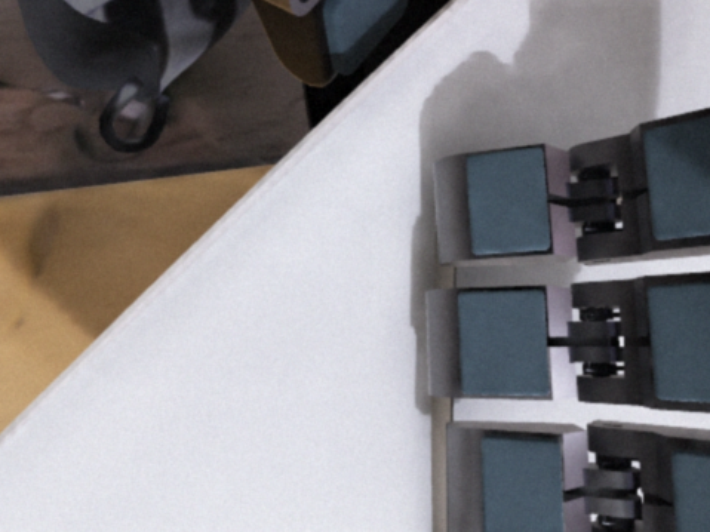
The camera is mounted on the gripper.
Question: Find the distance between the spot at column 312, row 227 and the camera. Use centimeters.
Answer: 13.7

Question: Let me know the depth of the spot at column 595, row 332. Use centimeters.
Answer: 13.0

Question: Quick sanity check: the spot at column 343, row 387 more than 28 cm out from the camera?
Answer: No

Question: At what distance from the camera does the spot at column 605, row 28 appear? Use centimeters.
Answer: 18.5

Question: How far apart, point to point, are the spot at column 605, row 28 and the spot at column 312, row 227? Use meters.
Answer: 0.120

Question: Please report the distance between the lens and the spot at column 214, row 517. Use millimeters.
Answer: 127

